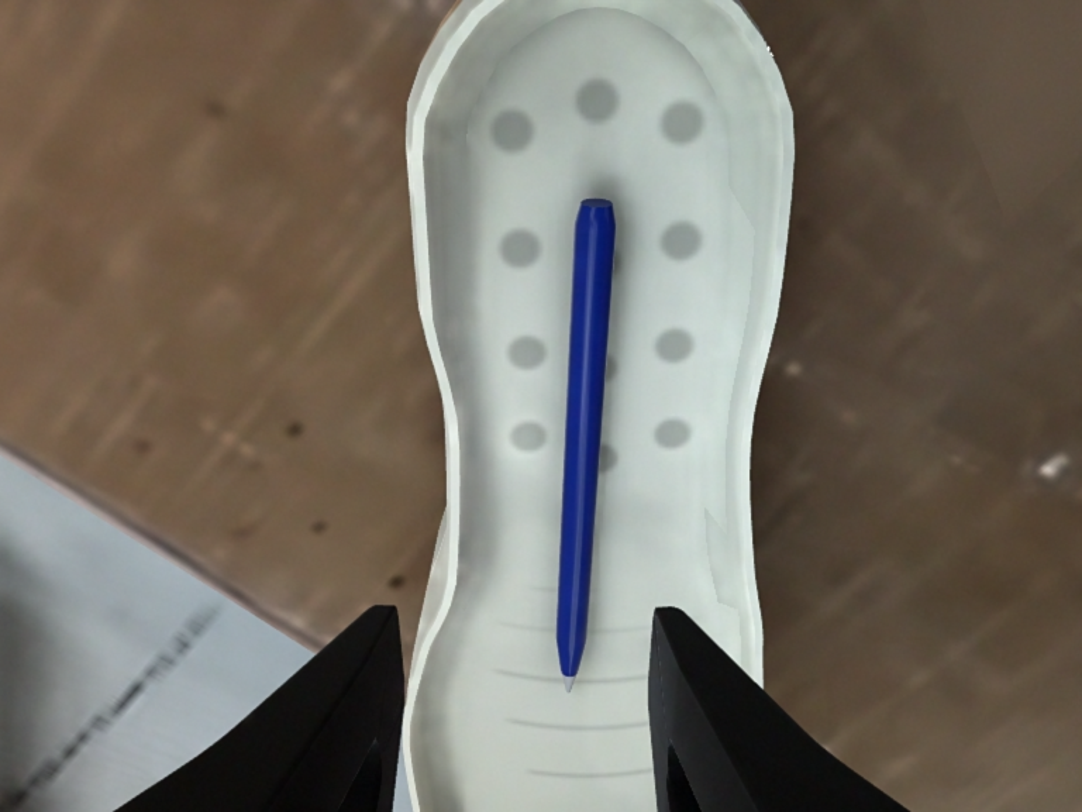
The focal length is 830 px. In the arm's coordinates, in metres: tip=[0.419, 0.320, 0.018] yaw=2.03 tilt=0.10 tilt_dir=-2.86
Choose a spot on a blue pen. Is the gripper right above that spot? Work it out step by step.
Blue pen: at (591, 269)
Where the gripper would land: (526, 396)
Error right in the image ≈ 0.012 m
Error up in the image ≈ 0.030 m
Image right, in the arm's axes = (cos(yaw), sin(yaw)) = (cos(2.03), sin(2.03)) = (-0.443, 0.896)
Image up, in the arm's axes = (-sin(yaw), cos(yaw)) = (-0.896, -0.443)
Move = error right × image right + error up × image up = 0.012 × (-0.443, 0.896) + 0.030 × (-0.896, -0.443) = (-0.032, -0.003) m
Goal = tip + move = (0.419, 0.320) + (-0.032, -0.003) = (0.387, 0.317) m
Distance to move = √((-0.032)² + (-0.003)²) = 0.032 m
Lined up (within 0.02 m)? 0.032 ≥ 0.02, so no
